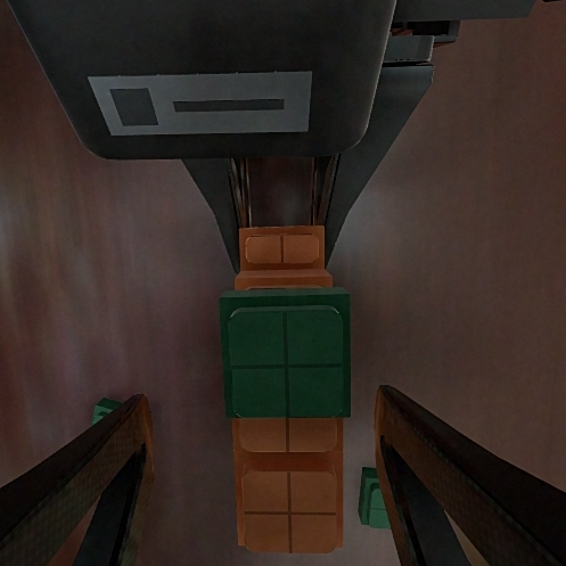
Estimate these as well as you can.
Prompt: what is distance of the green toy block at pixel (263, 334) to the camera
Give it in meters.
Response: 0.080 m

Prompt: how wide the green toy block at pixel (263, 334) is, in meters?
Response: 0.031 m

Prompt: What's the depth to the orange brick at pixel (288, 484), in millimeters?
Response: 96 mm

